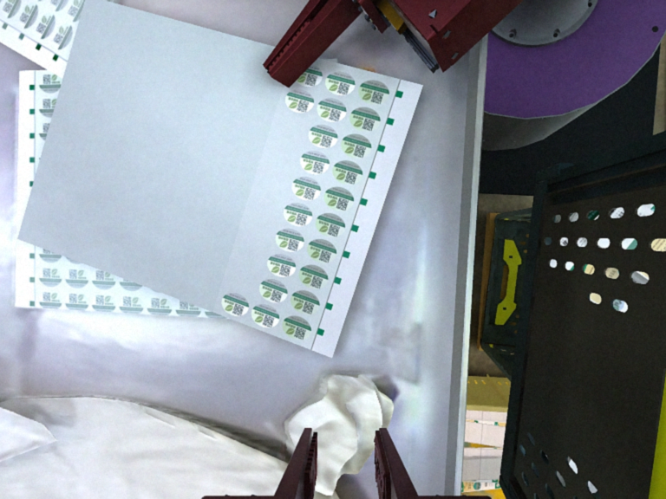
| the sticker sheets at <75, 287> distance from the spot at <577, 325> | 435 millimetres |
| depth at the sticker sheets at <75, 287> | 304 millimetres |
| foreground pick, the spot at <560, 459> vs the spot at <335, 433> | the spot at <335, 433> |
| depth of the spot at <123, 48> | 291 millimetres |
